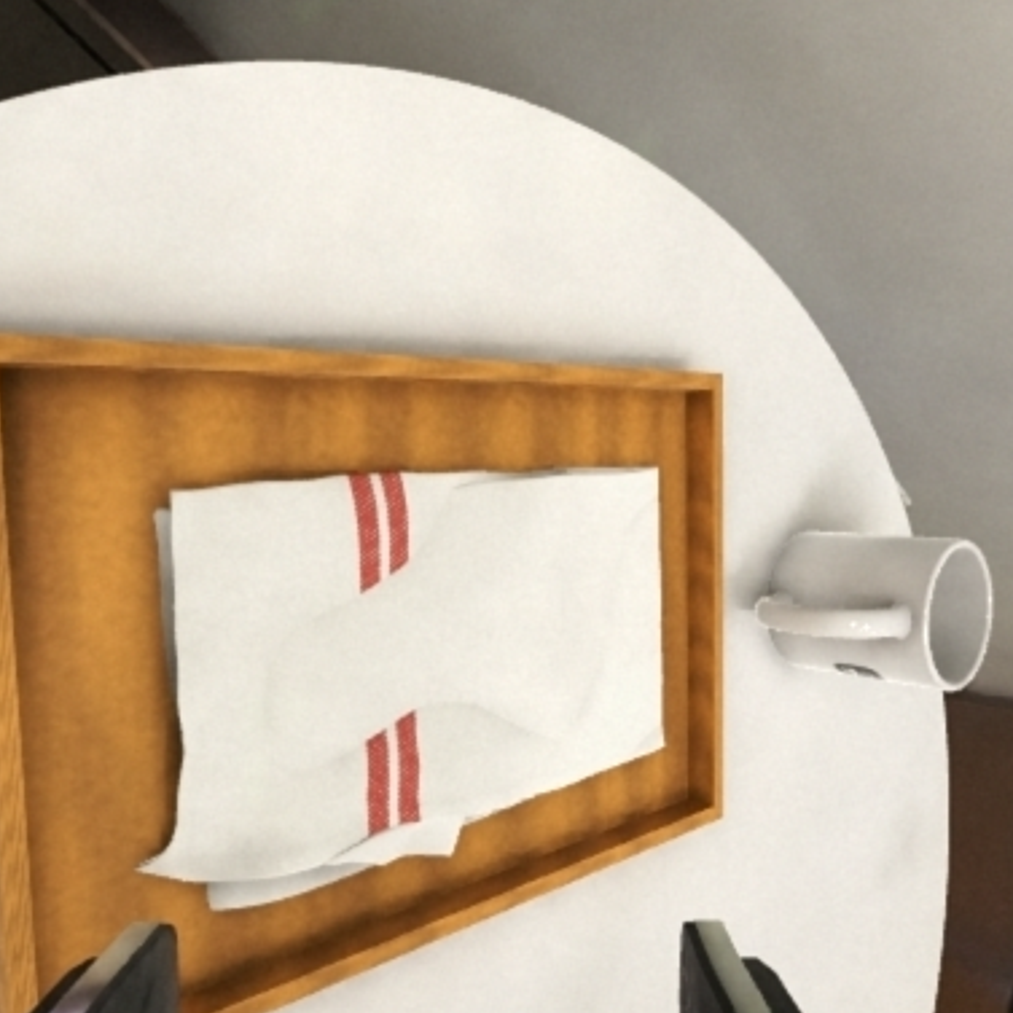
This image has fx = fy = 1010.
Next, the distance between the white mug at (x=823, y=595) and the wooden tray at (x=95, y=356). As the crow flies, the white mug at (x=823, y=595) to the wooden tray at (x=95, y=356) is 405 mm.
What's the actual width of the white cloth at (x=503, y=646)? To fit around the white cloth at (x=503, y=646), the fingers should spread 147 mm.
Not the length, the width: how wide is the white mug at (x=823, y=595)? To fit around the white mug at (x=823, y=595), the fingers should spread 79 mm.
